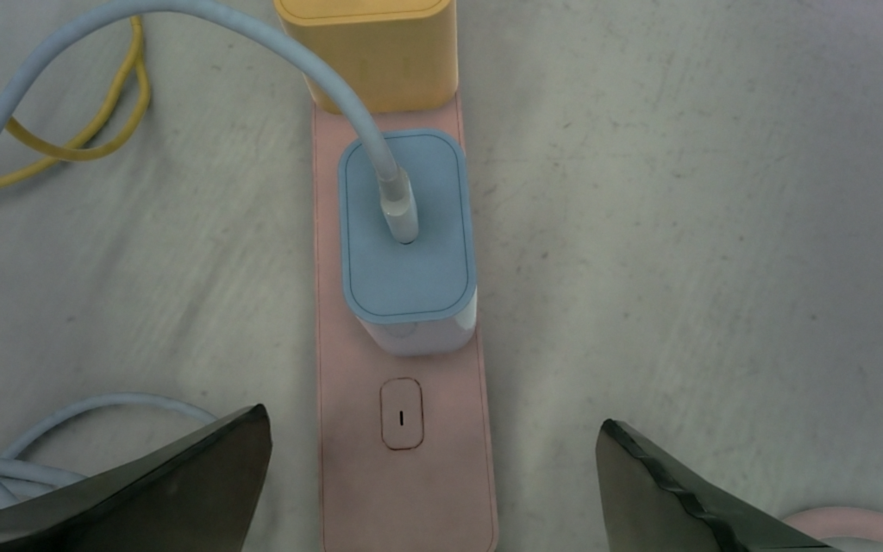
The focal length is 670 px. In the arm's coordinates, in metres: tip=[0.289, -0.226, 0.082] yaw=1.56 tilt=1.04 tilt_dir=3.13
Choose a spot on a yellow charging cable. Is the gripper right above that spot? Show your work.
Yellow charging cable: pixel (83, 137)
Where the gripper would land: (437, 417)
Error right in the image: about -0.121 m
Error up in the image: about 0.090 m
Image right, in the arm's axes = (cos(yaw), sin(yaw)) = (cos(1.56), sin(1.56)) = (0.011, 1.000)
Image up, in the arm's axes = (-sin(yaw), cos(yaw)) = (-1.000, 0.011)
Move = error right * image right + error up * image up = -0.121 * (0.011, 1.000) + 0.090 * (-1.000, 0.011) = (-0.091, -0.120) m
New position = tip + move = (0.289, -0.226) + (-0.091, -0.120) = (0.198, -0.346) m
Length of the move = sqrt((-0.091)^2 + (-0.120)^2) = 0.151 m
Lined up (within 0.02 m)? 0.151 >= 0.02, so no
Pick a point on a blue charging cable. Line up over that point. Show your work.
Blue charging cable: pixel (357, 111)
Where the gripper would land: (437, 417)
Error right in the image: about -0.011 m
Error up in the image: about 0.042 m
Image right, in the arm's axes = (cos(yaw), sin(yaw)) = (cos(1.56), sin(1.56)) = (0.011, 1.000)
Image up, in the arm's axes = (-sin(yaw), cos(yaw)) = (-1.000, 0.011)
Move = error right * image right + error up * image up = -0.011 * (0.011, 1.000) + 0.042 * (-1.000, 0.011) = (-0.042, -0.011) m
New position = tip + move = (0.289, -0.226) + (-0.042, -0.011) = (0.247, -0.237) m
Length of the move = sqrt((-0.042)^2 + (-0.011)^2) = 0.043 m
Lined up before the move (within 0.02 m)? 0.043 >= 0.02, so no
